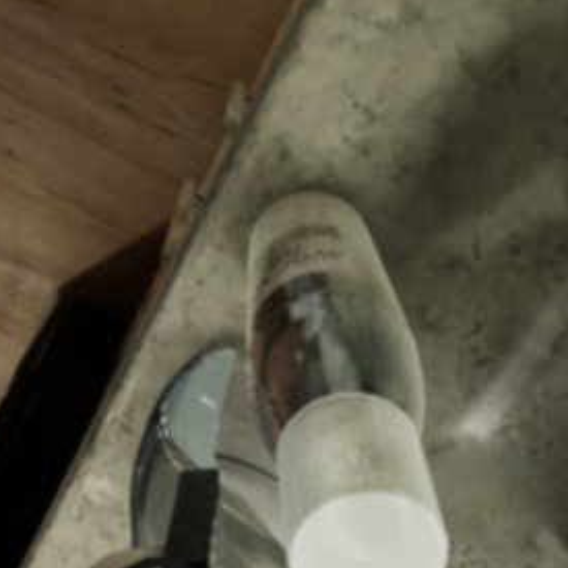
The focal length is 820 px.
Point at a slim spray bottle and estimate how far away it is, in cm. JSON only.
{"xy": [333, 341], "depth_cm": 21.5}
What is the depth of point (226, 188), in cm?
35.0
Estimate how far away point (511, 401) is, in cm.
39.0
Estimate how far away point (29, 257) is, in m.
1.273
